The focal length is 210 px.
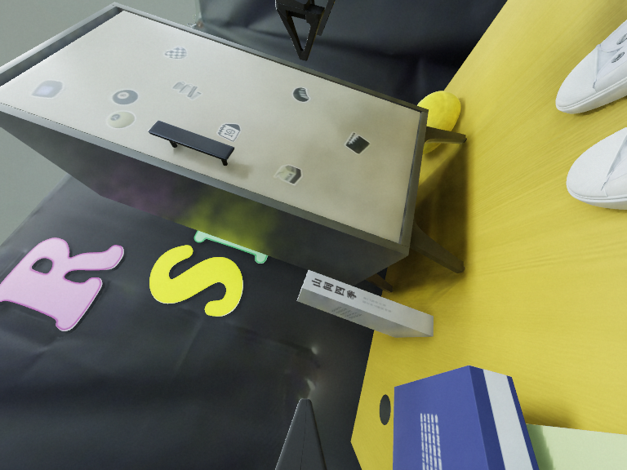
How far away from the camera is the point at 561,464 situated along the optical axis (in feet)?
0.502

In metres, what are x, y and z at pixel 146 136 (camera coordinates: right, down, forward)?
(-0.298, -0.176, 0.370)

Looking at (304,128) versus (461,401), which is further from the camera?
(304,128)

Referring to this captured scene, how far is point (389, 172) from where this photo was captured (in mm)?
408

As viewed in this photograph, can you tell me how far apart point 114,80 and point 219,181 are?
32.8 cm

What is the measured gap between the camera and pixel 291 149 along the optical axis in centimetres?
40.0

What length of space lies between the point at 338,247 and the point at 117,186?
550 mm

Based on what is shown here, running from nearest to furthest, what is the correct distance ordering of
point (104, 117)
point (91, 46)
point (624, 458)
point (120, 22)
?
point (624, 458), point (104, 117), point (91, 46), point (120, 22)

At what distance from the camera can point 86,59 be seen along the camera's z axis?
42.6 cm

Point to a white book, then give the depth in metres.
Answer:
(348, 301), 0.390 metres

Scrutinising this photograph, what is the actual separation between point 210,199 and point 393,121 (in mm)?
431

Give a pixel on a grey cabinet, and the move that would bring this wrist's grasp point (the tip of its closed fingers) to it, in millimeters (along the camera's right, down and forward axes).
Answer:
(262, 190), offset (-84, -153, 267)

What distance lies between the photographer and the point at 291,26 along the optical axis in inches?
12.32

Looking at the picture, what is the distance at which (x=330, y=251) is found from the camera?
43.4 cm

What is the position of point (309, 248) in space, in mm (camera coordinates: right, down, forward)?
(-8, 30, 456)

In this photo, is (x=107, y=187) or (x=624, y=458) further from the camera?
(x=107, y=187)

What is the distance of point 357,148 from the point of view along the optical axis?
1.387 feet

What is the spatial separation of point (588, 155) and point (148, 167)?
0.588 metres

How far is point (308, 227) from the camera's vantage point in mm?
365
